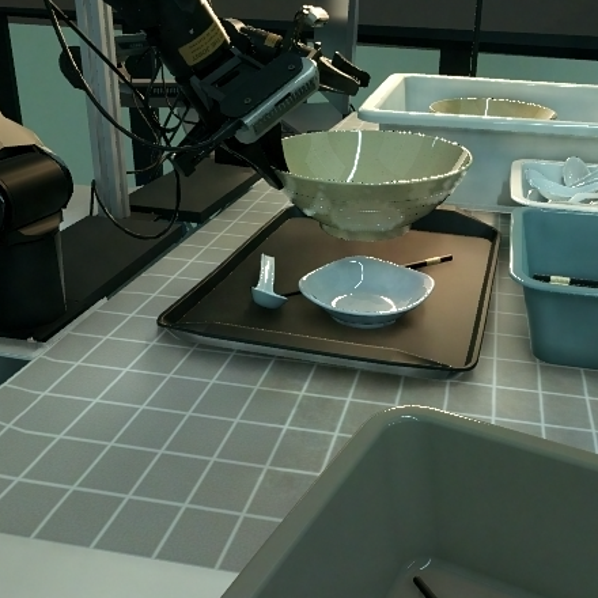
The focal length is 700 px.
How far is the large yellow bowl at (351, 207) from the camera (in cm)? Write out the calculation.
True span ~ 16.9 cm
Edges: (284, 185), (458, 185)
Apparent span = 458 - 284 = 174 px
Distance = focal length * true span / apparent span = 700 * 16.9 / 174 = 68.0 cm
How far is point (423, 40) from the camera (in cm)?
244.0
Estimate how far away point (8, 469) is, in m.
0.49
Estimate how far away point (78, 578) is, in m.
0.41
